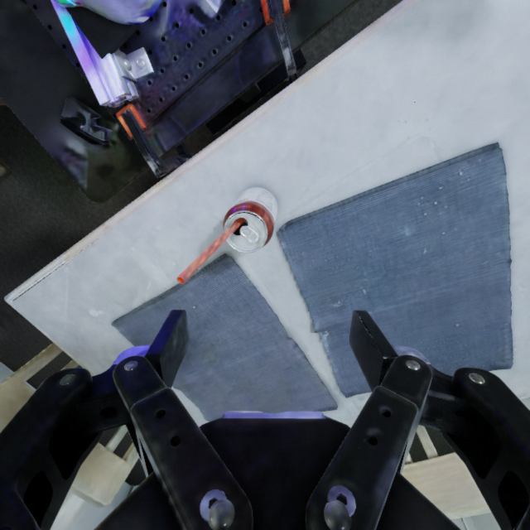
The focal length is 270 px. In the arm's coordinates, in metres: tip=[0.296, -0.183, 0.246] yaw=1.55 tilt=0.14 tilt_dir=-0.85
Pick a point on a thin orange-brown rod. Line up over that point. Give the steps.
Thin orange-brown rod: pixel (204, 257)
Spot straight below the gripper: (286, 197)
Error right in the image: about -0.078 m
Error up in the image: about -0.024 m
Image right, in the arm's axes = (cos(yaw), sin(yaw)) = (cos(1.55), sin(1.55)) = (0.021, 1.000)
Image up, in the arm's axes = (-sin(yaw), cos(yaw)) = (-1.000, 0.021)
Move = error right * image right + error up * image up = -0.078 * (0.021, 1.000) + (-0.024) * (-1.000, 0.021) = (0.022, -0.079) m
New position = tip + move = (0.296, -0.183) + (0.022, -0.079) = (0.318, -0.262) m
Distance to move = sqrt(0.022^2 + (-0.079)^2) = 0.082 m
Already lined up (within 0.02 m)? 0.082 >= 0.02, so no
